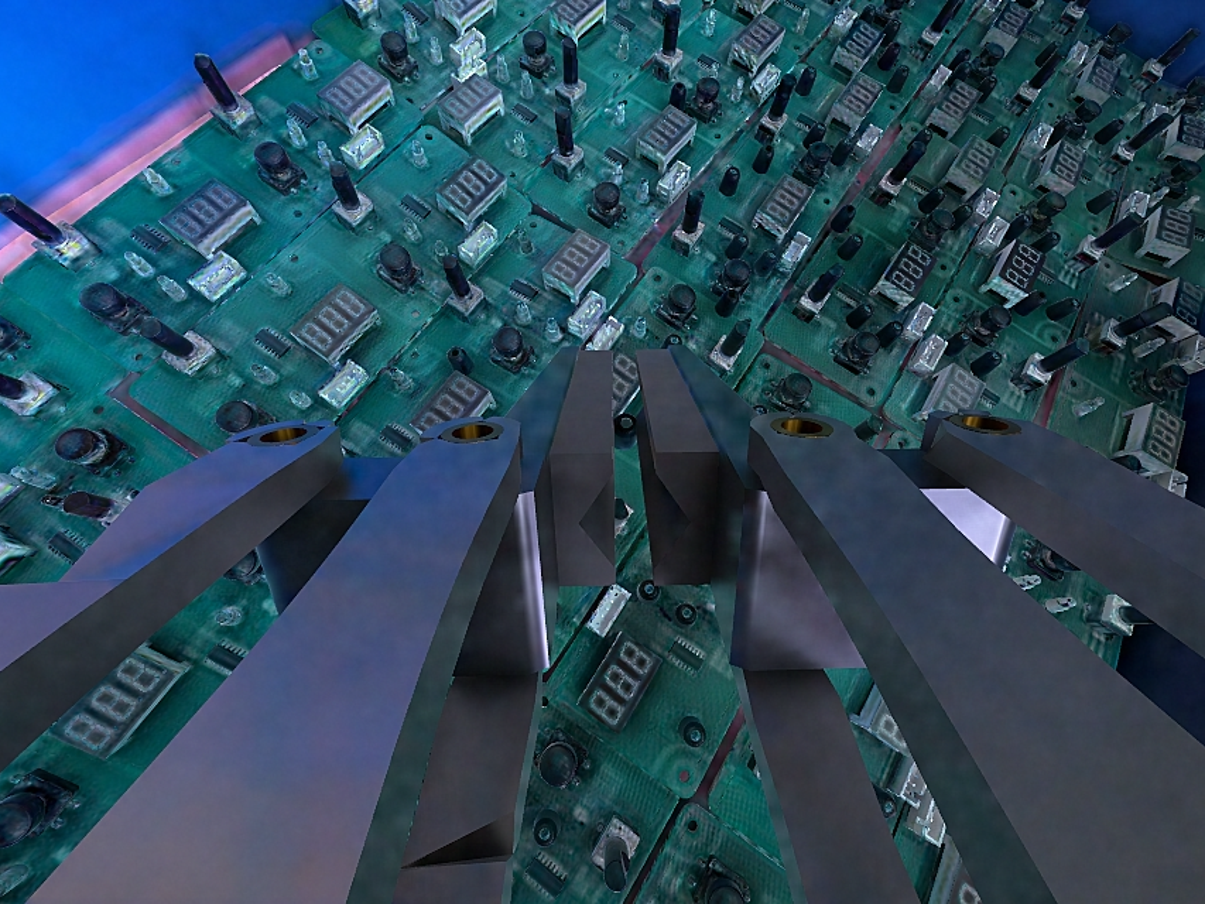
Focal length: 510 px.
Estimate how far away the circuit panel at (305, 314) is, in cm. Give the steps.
Physical size ≈ 13.6 cm
Endpoints: (172, 426), (488, 161)
Apparent size = sqrt((488 - 172)^2 + (426 - 161)^2) = 412 px
Depth = focal length * physical size / apparent size = 510 * 13.6 / 412 = 16.8 cm
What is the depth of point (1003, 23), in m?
0.248
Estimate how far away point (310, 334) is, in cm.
16.1
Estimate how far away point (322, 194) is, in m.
0.186
